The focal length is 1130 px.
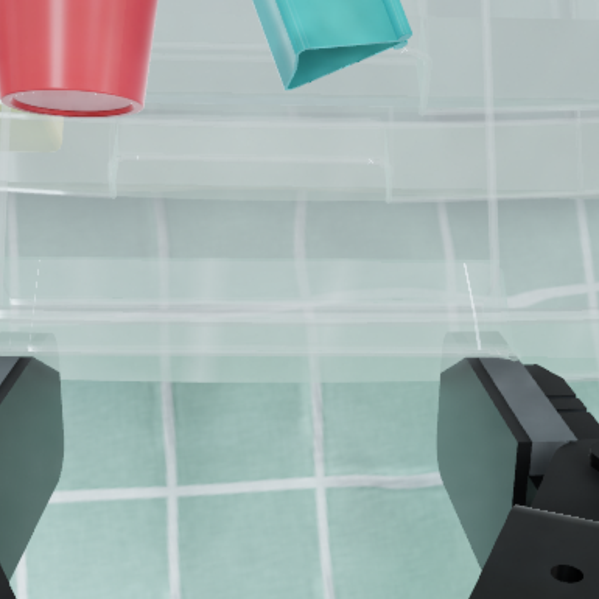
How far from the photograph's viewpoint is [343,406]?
0.289 meters

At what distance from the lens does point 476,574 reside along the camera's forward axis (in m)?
0.279

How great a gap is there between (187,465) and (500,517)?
166 millimetres

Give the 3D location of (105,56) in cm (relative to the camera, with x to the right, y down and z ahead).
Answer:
(-2.6, -3.2, 15.1)

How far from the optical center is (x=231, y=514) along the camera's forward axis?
283 mm

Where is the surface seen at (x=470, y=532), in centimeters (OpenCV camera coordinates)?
(2.2, 2.9, 14.2)

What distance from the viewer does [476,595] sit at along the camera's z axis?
0.271ft

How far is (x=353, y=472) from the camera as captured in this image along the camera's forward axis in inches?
11.28

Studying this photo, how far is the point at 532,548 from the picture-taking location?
0.089m

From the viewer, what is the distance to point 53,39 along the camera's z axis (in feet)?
0.489

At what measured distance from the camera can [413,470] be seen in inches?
11.25

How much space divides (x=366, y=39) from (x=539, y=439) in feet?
0.230

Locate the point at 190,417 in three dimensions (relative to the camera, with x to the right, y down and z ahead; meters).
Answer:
(-0.028, 0.030, 0.288)

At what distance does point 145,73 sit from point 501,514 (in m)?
0.078

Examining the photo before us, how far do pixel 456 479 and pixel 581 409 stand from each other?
0.020 metres

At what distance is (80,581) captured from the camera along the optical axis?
0.278 metres

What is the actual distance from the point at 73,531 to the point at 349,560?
6.9 cm

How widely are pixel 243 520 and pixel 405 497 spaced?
1.62 inches
